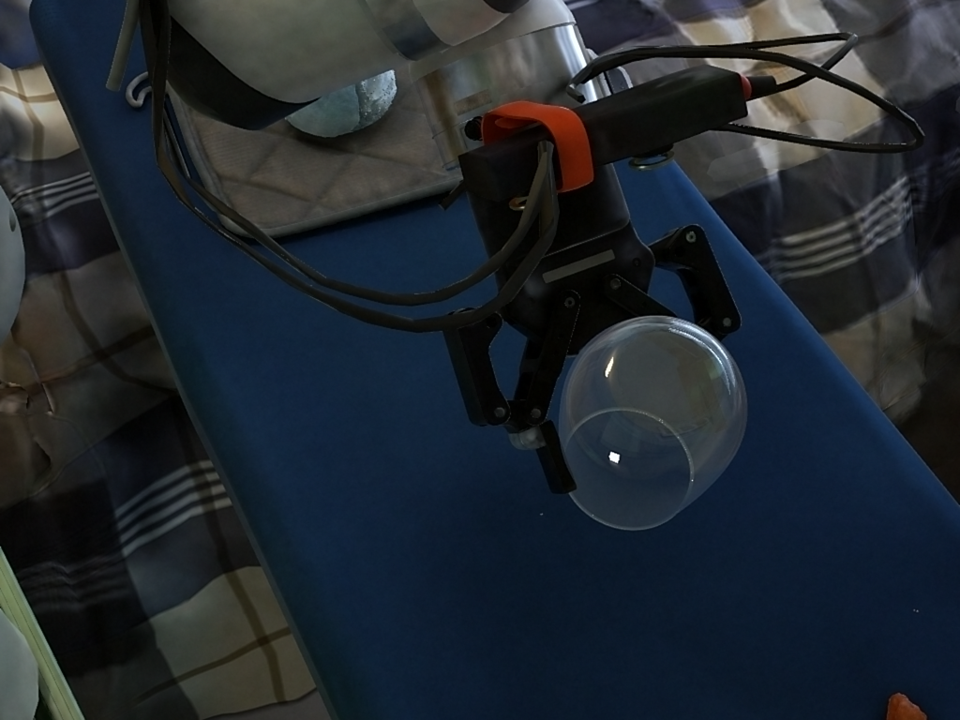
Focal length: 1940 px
the glass at [674, 412] est. width = 9.0 centimetres
viewer distance to the glass at [674, 412] = 90.6 centimetres
